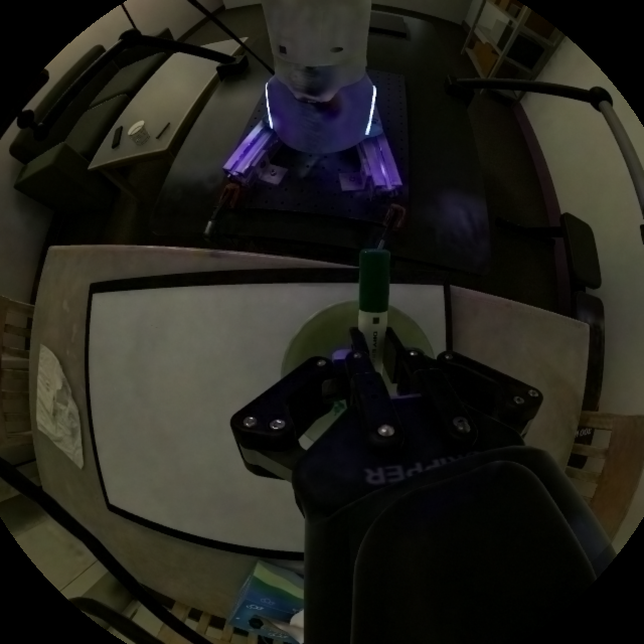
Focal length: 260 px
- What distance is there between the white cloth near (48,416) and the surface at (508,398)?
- 73.5 cm
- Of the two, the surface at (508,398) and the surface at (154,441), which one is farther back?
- the surface at (154,441)
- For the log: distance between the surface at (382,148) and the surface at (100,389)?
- 59.1 cm
